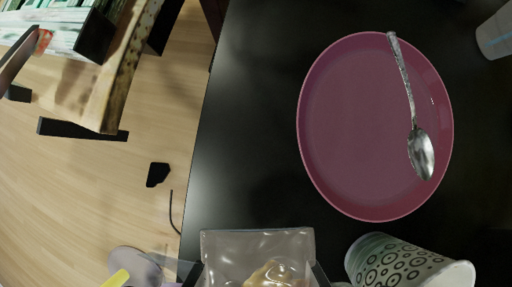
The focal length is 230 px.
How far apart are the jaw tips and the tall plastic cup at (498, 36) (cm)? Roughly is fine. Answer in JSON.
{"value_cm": 41}
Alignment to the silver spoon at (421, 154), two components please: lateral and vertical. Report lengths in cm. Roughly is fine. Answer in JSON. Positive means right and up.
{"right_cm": 18, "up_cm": 7}
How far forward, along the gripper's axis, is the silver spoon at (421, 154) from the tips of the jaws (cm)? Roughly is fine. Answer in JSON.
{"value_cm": 6}
